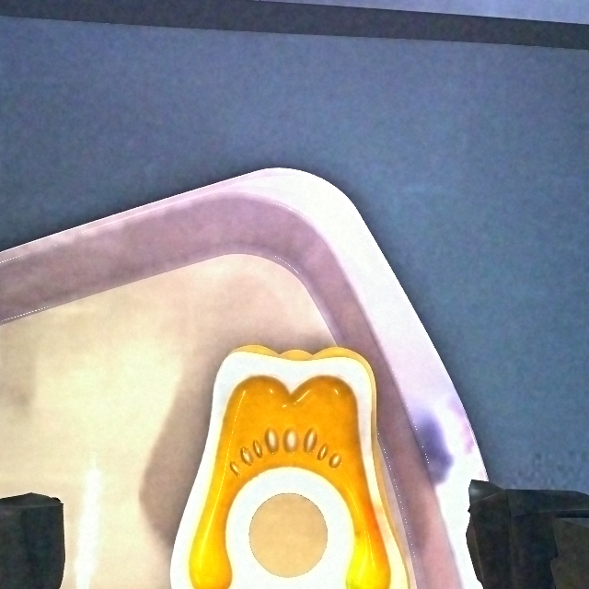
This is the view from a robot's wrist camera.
Q1. Range to pixel (150, 19)?
A1. Around 6.3 inches

Q2. Could you check which is nearer to the camera, pixel (198, 84) or pixel (43, 551)?
A2. Pixel (43, 551)

Q3. Please estimate how far pixel (198, 84) lies from pixel (303, 443).
A3. Around 3.9 inches

Q4. How far is pixel (405, 579) from where the picture was taken?
A4. Around 4.6 inches

